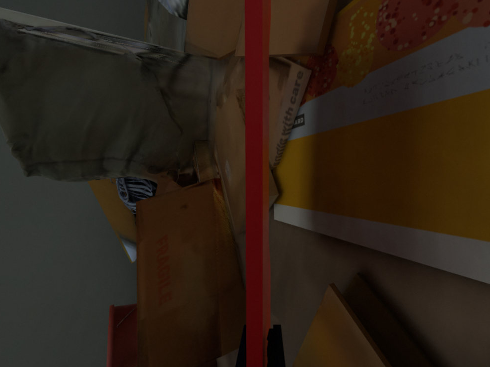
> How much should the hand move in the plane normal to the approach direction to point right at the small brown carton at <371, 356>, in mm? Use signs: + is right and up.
(97, -98)
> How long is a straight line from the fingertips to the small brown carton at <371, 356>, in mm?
167
